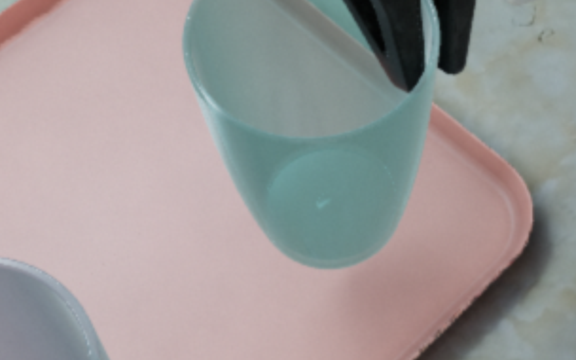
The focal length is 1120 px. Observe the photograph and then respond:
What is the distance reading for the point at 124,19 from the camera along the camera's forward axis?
1.857ft

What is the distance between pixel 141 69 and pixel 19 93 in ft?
0.190

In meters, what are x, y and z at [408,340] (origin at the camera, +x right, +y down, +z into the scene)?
(0.051, 0.068, 0.472)

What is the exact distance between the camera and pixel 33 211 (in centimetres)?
51.9

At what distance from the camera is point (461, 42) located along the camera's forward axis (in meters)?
0.350

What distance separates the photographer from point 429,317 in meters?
0.476

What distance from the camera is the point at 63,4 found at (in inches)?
22.57

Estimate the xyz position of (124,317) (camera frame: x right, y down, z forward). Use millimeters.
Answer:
(-70, 59, 490)

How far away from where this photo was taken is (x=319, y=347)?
1.557ft

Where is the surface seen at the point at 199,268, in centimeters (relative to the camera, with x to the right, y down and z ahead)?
(-3.8, 3.9, 49.8)

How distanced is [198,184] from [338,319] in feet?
0.305

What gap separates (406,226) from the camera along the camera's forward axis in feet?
1.633

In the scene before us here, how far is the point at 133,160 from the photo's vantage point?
0.527 m

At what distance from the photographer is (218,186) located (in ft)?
1.694

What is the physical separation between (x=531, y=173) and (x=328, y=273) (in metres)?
0.106
